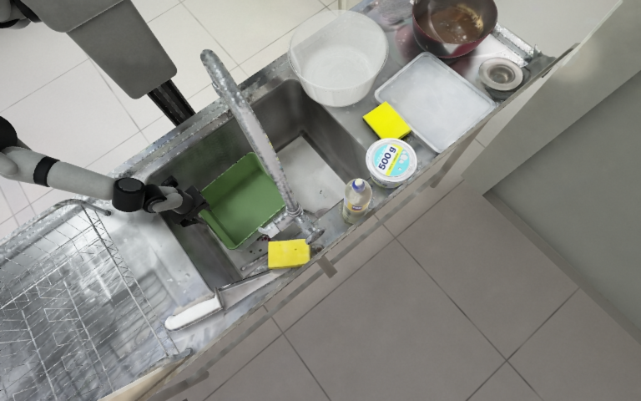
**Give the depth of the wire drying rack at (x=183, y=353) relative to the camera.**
The depth is 2.3 feet.

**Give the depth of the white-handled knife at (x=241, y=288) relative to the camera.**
The depth is 2.6 feet.

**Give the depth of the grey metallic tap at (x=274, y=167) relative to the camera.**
The depth is 1.2 feet.

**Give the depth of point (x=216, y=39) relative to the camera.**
The depth is 7.3 feet.

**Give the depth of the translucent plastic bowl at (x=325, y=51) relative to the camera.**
The depth is 3.3 feet.

